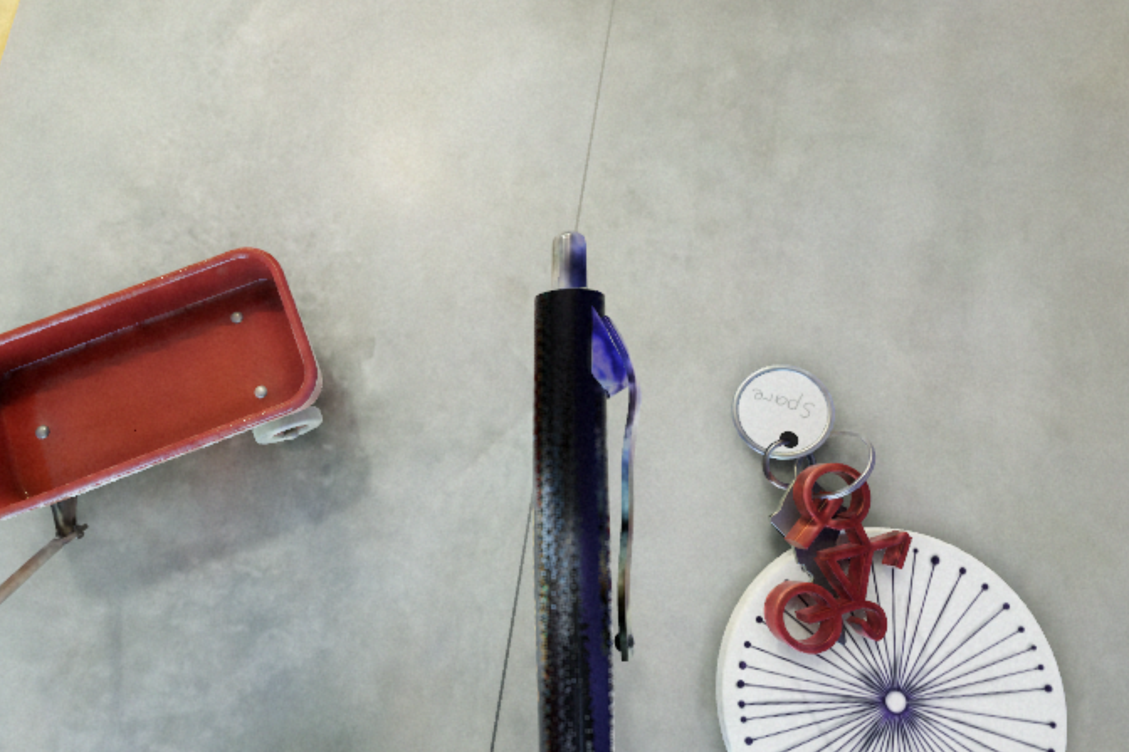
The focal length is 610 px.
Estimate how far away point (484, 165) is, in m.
0.22
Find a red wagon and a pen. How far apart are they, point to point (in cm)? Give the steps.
Red wagon: at (197, 360), depth ≈ 18.6 cm
Pen: at (573, 432), depth ≈ 8.8 cm
Difference across the image ≈ 10.3 cm
Depth difference = 18.6 - 8.8 = 9.8 cm
Distance = sqrt(difference across the image^2 + depth difference^2) = sqrt(10.3^2 + 9.8^2) = 14.2 cm
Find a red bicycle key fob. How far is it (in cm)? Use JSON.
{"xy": [810, 519], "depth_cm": 18.6}
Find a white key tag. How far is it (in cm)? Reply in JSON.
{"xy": [770, 403], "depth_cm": 20.4}
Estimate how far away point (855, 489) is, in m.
0.18
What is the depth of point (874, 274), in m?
0.21
